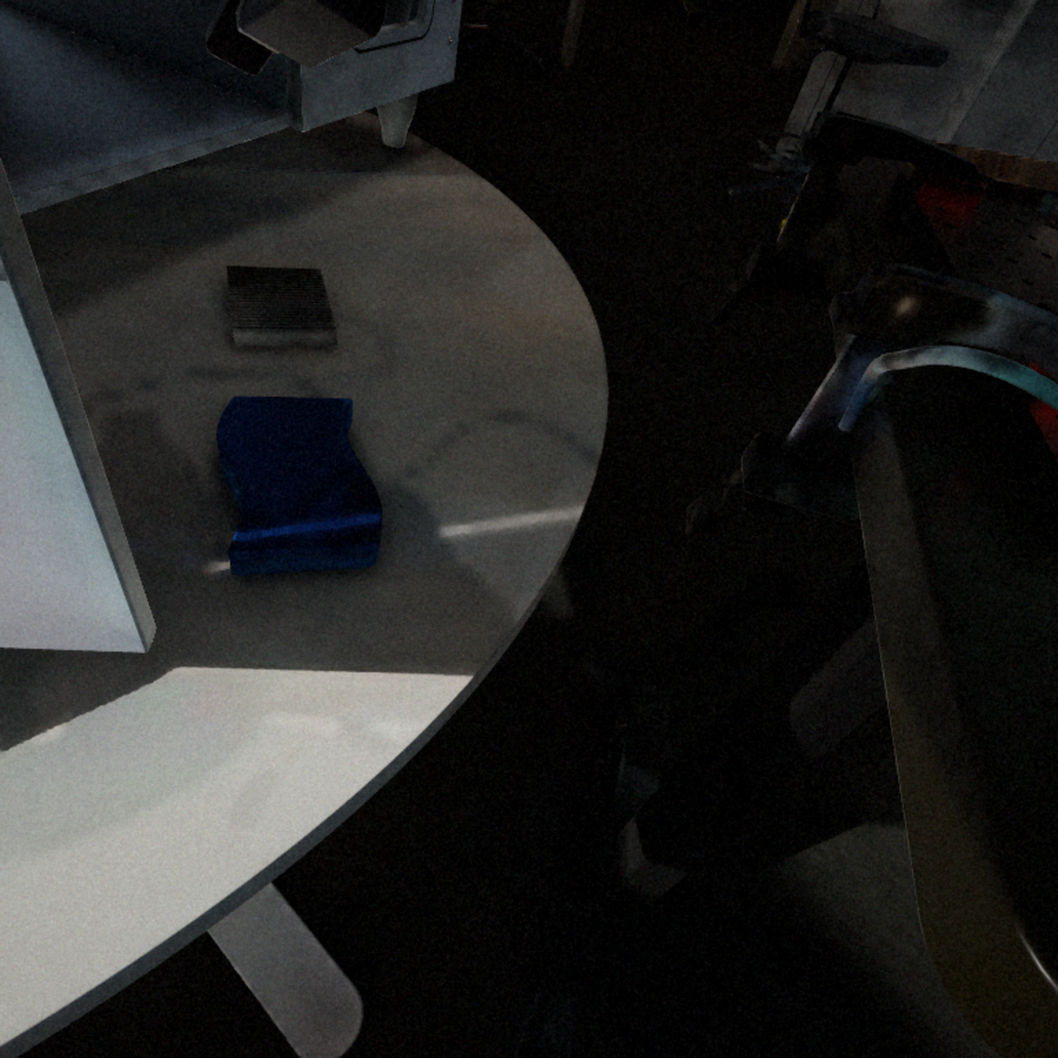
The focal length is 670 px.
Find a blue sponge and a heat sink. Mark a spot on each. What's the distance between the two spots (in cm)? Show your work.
Blue sponge: pixel (310, 460), depth ≈ 33.0 cm
Heat sink: pixel (283, 317), depth ≈ 42.1 cm
Difference across the image ≈ 11.0 cm
Depth difference = 42.1 - 33.0 = 9.1 cm
Straight-line distance = sqrt(difference across the image^2 + depth difference^2) = sqrt(11.0^2 + 9.1^2) = 14.3 cm
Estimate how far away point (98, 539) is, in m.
0.161
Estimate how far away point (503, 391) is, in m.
0.434
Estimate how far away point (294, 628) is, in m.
0.284
